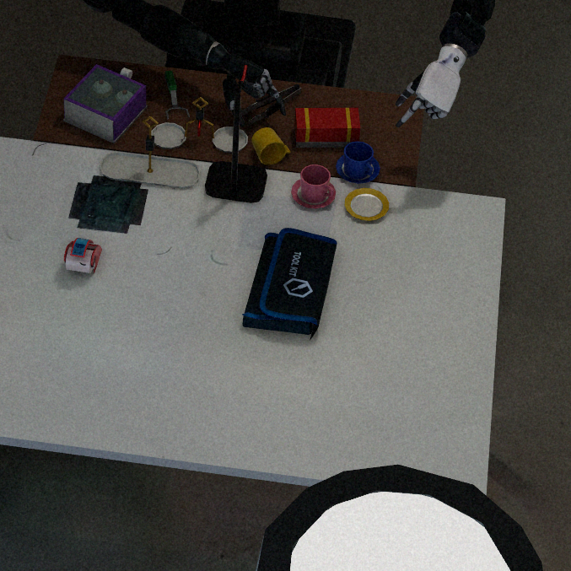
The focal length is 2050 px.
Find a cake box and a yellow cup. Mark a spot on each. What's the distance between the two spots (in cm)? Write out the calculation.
Cake box: at (105, 93), depth ≈ 440.1 cm
Yellow cup: at (262, 139), depth ≈ 432.9 cm
Gap in the image plane ≈ 35.1 cm
Depth gap = 440.1 − 432.9 = 7.2 cm
Straight-line distance = √(gap in the image plane² + depth gap²) = √(35.1² + 7.2²) = 35.8 cm
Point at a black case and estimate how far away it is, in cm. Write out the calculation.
Position in the image: (300, 304)
Edges: (255, 274), (327, 291)
Size in the image = √((327 − 255)² + (291 − 274)²) = 74 px
Real size ≈ 14.9 cm
Depth = focal length × real size ÷ size in the image = 2050 × 14.9 ÷ 74 = 412.8 cm
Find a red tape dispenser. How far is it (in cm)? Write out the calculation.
Position in the image: (77, 258)
Edges: (79, 271), (85, 238)
Size in the image = √((85 − 79)² + (271 − 238)²) = 34 px
Real size ≈ 6.6 cm
Depth = focal length × real size ÷ size in the image = 2050 × 6.6 ÷ 34 = 397.9 cm
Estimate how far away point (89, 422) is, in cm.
385.8
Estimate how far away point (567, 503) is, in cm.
465.0
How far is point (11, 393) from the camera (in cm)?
390.3
